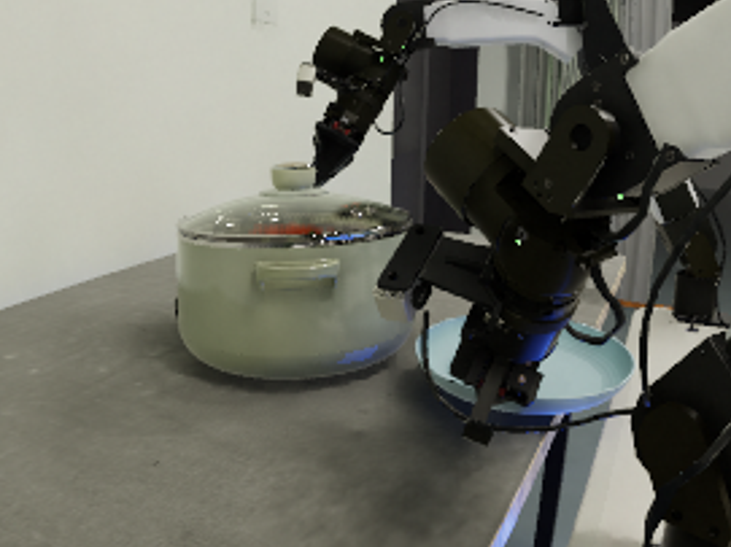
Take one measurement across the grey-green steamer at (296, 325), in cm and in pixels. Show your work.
Actual size ≈ 12.3 cm
Endpoints: (292, 242), (299, 379)
Size in pixels = √((299 − 292)² + (379 − 242)²) = 137 px
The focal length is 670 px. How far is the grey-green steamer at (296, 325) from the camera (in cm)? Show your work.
Depth = focal length × actual size ÷ size in pixels = 670 × 12.3 ÷ 137 = 60.2 cm
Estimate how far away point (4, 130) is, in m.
0.758
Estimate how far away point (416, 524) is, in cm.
40.7
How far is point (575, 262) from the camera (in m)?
0.337
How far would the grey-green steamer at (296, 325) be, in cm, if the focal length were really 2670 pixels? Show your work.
Depth = focal length × actual size ÷ size in pixels = 2670 × 12.3 ÷ 137 = 239.7 cm
